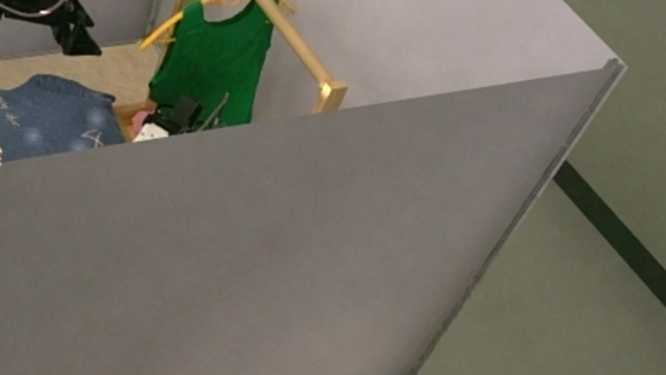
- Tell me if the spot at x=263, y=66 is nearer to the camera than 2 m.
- Nope
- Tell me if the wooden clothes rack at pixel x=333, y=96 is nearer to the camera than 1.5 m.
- Nope
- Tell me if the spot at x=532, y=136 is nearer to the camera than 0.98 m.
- Nope
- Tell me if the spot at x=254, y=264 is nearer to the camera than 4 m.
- Yep
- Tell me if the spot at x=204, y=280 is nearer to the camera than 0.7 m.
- Nope
